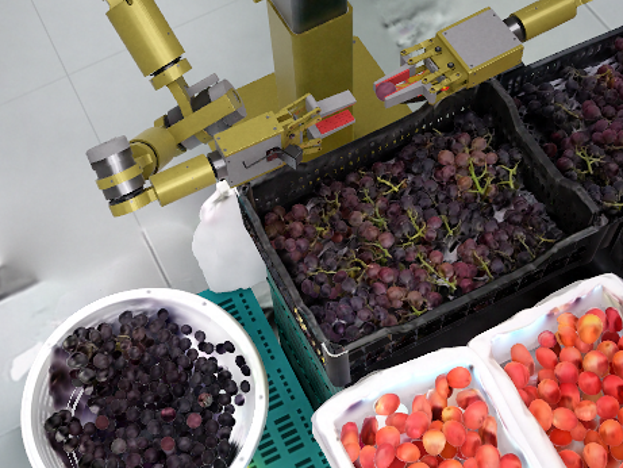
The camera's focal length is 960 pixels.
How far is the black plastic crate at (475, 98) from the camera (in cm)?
174.7
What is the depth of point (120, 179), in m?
1.354
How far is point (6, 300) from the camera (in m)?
2.662
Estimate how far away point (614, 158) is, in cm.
180.6
